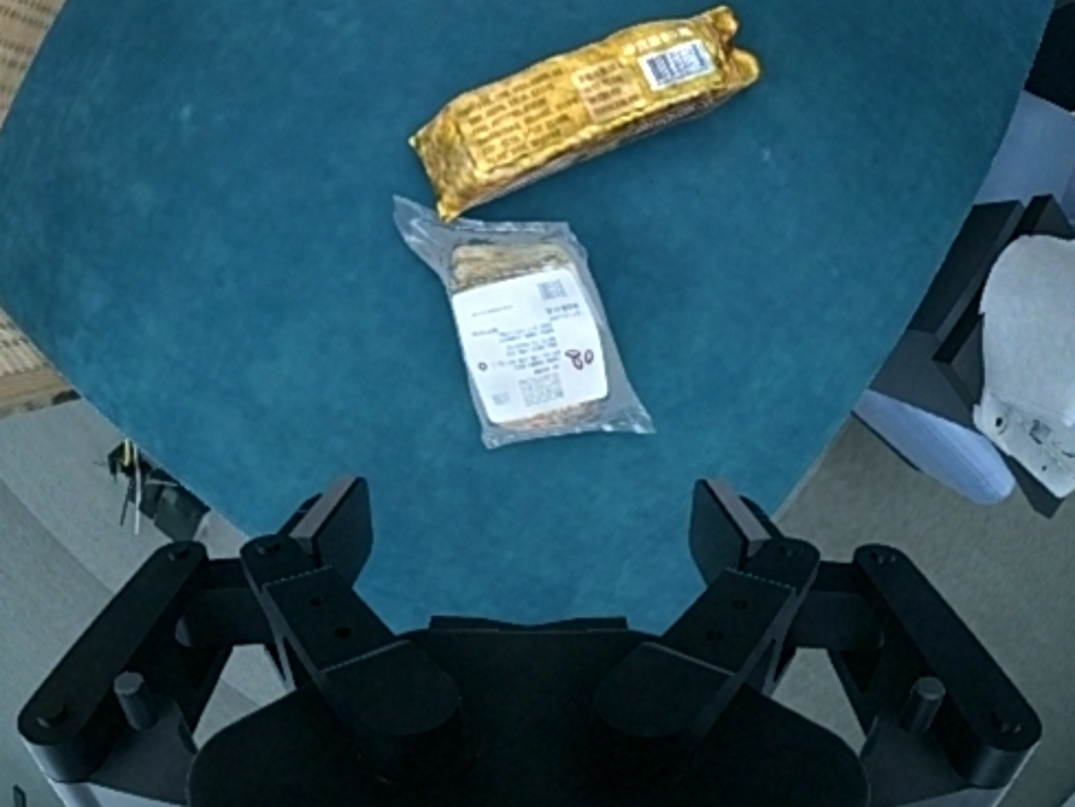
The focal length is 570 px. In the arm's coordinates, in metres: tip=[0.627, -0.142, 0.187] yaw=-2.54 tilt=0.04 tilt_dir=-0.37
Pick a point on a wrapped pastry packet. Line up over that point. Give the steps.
Wrapped pastry packet: at (539, 335)
Spot straight below the gripper: (538, 398)
Offset right in the picture ≈ 0.000 m
Offset up in the picture ≈ 0.032 m
Picture right, in the arm's axes = (cos(yaw), sin(yaw)) = (cos(-2.54), sin(-2.54)) = (-0.824, -0.566)
Picture up, in the arm's axes = (-sin(yaw), cos(yaw)) = (0.566, -0.824)
Move = offset right · picture right + offset up · picture up = 0.000 · (-0.824, -0.566) + 0.032 · (0.566, -0.824) = (0.018, -0.026) m
Goal = tip + move = (0.627, -0.142) + (0.018, -0.026) = (0.645, -0.168) m
Length of the move = √(0.018² + (-0.026)²) = 0.032 m
Lined up before moving (within 0.02 m)? 0.032 ≥ 0.02, so no
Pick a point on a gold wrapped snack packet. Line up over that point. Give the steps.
Gold wrapped snack packet: at (524, 106)
Spot straight below the gripper: (538, 398)
Offset right in the picture ≈ -0.008 m
Offset up in the picture ≈ 0.147 m
Picture right, in the arm's axes = (cos(yaw), sin(yaw)) = (cos(-2.54), sin(-2.54)) = (-0.824, -0.566)
Picture up, in the arm's axes = (-sin(yaw), cos(yaw)) = (0.566, -0.824)
Move = offset right · picture right + offset up · picture up = -0.008 · (-0.824, -0.566) + 0.147 · (0.566, -0.824) = (0.090, -0.117) m
Goal = tip + move = (0.627, -0.142) + (0.090, -0.117) = (0.717, -0.259) m
Length of the move = √(0.090² + (-0.117)²) = 0.148 m
Lined up before moving (within 0.02 m)? 0.148 ≥ 0.02, so no
